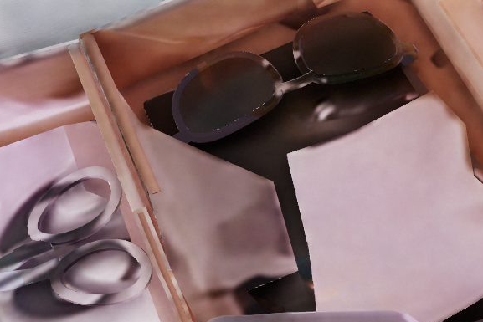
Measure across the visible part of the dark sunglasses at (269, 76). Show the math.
Real span ~ 12.4 cm
Opposite edges: (172, 115), (391, 29)
Span in pixels = sqrt((391 - 172)**2 + (115 - 29)**2) = 235 px
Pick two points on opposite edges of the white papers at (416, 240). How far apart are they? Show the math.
Real span ~ 10.1 cm
Opposite edges: (365, 124), (449, 316)
Span in pixels = sqrt((449 - 365)**2 + (316 - 124)**2) = 210 px
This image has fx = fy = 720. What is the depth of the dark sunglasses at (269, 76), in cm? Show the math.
Distance = focal length * real span / span in pixels = 720 * 12.4 / 235 = 38.0 cm
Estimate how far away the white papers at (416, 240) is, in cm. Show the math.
Distance = focal length * real span / span in pixels = 720 * 10.1 / 210 = 34.6 cm
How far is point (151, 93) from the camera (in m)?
0.39
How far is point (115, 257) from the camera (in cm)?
32.2
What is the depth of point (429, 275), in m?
0.33
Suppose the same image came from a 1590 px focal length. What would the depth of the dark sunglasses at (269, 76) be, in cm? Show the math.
Distance = focal length * real span / span in pixels = 1590 * 12.4 / 235 = 83.9 cm
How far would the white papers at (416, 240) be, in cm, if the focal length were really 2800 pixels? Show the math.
Distance = focal length * real span / span in pixels = 2800 * 10.1 / 210 = 134.7 cm
